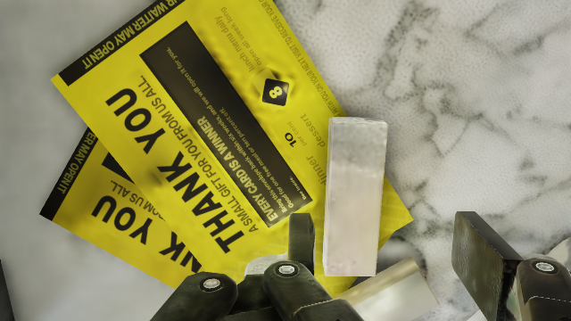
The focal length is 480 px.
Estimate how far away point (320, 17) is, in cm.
21.3
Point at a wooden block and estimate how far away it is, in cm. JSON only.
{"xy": [359, 209], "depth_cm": 21.9}
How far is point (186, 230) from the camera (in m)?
0.240
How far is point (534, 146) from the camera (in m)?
0.232
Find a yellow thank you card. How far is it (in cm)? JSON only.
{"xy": [84, 209], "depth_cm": 23.7}
